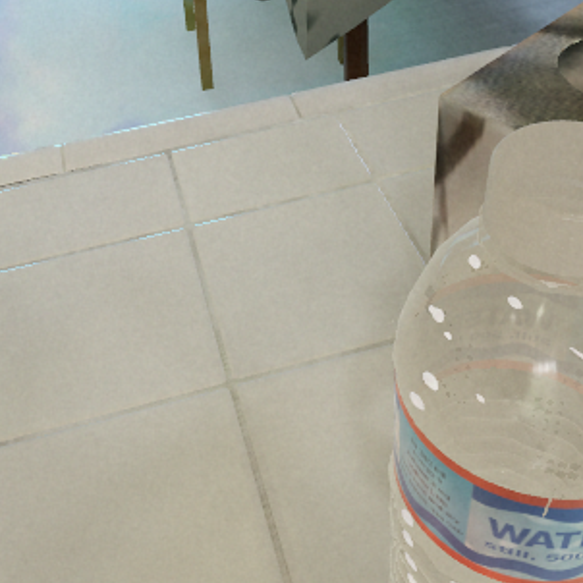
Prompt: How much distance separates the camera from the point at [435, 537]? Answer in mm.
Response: ~202 mm.

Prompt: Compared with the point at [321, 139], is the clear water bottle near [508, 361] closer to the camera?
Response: Yes.

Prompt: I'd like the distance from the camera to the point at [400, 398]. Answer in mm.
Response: ~186 mm.

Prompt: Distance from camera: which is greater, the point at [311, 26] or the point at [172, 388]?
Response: The point at [311, 26].

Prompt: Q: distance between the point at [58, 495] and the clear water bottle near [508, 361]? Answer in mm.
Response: ~232 mm.

